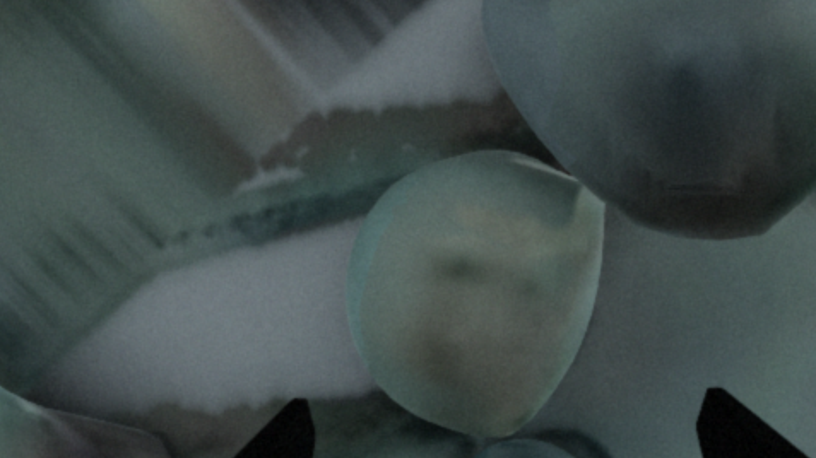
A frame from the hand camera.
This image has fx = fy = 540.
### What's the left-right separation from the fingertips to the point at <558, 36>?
right 1.5 cm

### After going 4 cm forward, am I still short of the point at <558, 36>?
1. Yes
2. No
1.

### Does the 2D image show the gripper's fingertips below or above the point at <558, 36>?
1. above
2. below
2.

